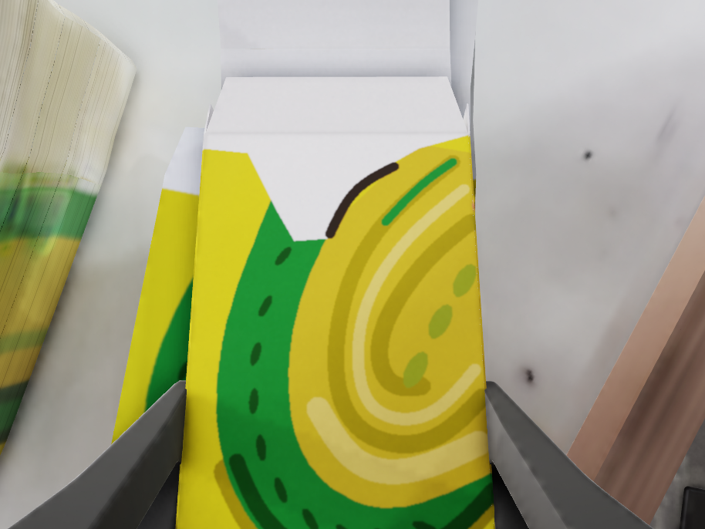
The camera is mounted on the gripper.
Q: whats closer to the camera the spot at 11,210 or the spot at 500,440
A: The spot at 500,440
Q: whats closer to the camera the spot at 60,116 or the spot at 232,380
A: The spot at 232,380
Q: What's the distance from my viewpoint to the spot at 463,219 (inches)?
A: 4.6 in
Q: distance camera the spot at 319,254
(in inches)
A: 4.5 in
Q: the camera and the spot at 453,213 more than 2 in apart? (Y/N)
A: Y
